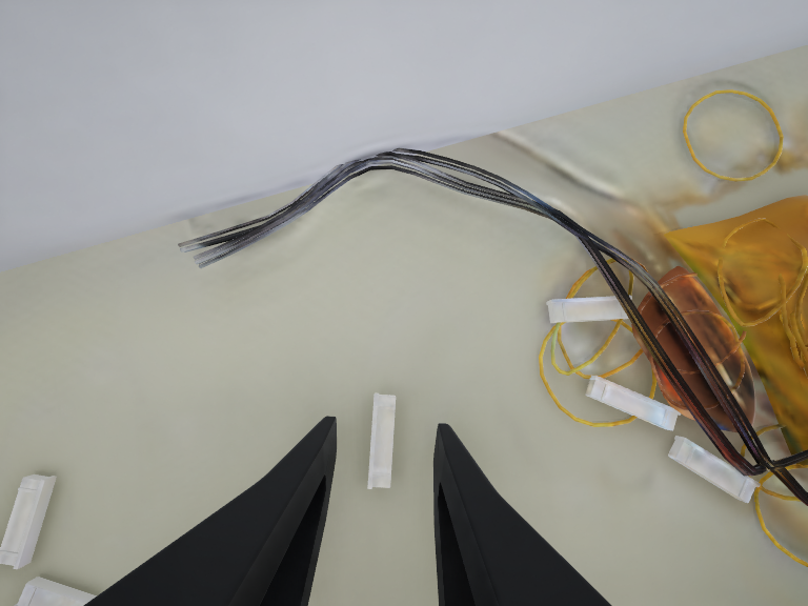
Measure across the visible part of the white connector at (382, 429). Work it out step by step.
True span ≈ 3.0 cm
Edge pixels: (379, 487), (385, 394)
Span in the image = sqrt((385 - 379)^2 + (487 - 394)^2) = 93 px
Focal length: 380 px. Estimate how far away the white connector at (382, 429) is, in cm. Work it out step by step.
Distance from the camera = focal length * true span / span in the image = 380 * 3.0 / 93 = 12.3 cm
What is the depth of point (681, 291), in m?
0.142
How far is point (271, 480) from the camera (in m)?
0.071
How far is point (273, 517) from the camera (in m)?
0.060
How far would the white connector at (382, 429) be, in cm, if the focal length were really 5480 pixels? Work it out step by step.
Distance from the camera = focal length * true span / span in the image = 5480 * 3.0 / 93 = 176.8 cm
